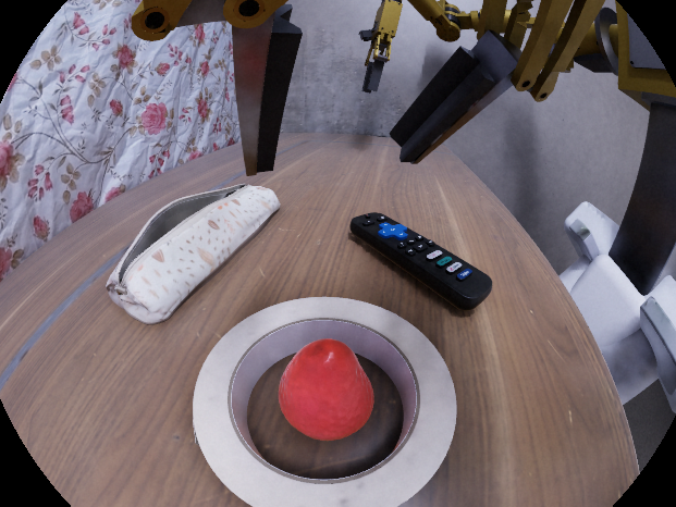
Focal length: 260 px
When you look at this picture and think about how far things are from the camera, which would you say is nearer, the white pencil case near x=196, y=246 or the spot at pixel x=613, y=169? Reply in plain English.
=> Between the white pencil case near x=196, y=246 and the spot at pixel x=613, y=169, the one closer to the camera is the white pencil case near x=196, y=246.
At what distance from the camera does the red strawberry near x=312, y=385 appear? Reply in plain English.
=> Judging by eye, the red strawberry near x=312, y=385 is 8.0cm from the camera.
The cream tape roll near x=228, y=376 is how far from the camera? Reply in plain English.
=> Along the camera's viewing axis, the cream tape roll near x=228, y=376 is 9.7cm out.
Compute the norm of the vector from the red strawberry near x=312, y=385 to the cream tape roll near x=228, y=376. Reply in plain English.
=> Taking depth into account, the red strawberry near x=312, y=385 and the cream tape roll near x=228, y=376 are 4.4cm apart.
